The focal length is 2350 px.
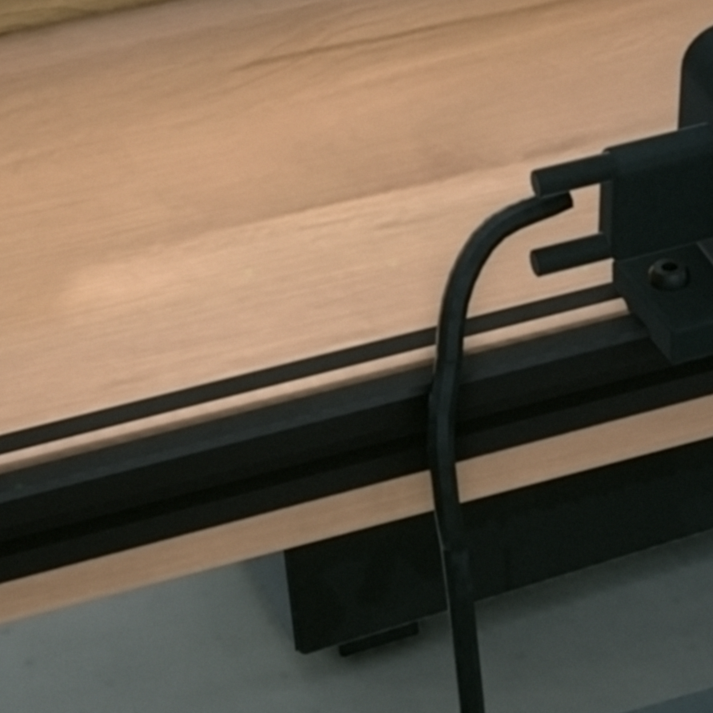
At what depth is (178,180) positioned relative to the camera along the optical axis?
0.507 metres

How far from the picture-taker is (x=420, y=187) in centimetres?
49.7

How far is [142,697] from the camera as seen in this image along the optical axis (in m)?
1.603

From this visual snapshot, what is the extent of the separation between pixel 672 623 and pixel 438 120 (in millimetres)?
1146

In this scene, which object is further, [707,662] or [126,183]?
[707,662]

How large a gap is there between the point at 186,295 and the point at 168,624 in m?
1.217

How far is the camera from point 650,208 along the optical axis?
1.404ft

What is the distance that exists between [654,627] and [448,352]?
48.16 inches

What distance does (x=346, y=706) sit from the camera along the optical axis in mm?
1581

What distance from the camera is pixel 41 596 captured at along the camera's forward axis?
446 millimetres

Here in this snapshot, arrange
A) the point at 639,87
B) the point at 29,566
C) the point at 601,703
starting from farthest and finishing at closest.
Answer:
the point at 601,703, the point at 639,87, the point at 29,566

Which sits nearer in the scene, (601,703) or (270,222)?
(270,222)

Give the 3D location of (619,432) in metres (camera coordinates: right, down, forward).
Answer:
(0.053, 0.015, 0.471)

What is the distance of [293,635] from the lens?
5.176 ft

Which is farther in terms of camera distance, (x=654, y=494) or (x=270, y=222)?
(x=654, y=494)

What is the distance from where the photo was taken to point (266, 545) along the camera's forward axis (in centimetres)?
45.7

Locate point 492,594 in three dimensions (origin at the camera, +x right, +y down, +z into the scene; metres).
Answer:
(0.093, 0.163, 1.617)

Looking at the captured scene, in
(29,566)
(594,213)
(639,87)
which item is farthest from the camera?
(639,87)

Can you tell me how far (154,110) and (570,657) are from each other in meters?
1.117

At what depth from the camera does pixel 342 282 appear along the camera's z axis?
1.537 ft

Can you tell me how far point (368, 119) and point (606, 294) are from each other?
0.090 meters

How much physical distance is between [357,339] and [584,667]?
1.173m

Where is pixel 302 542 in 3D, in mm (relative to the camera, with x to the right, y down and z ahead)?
(-11, 36, 460)
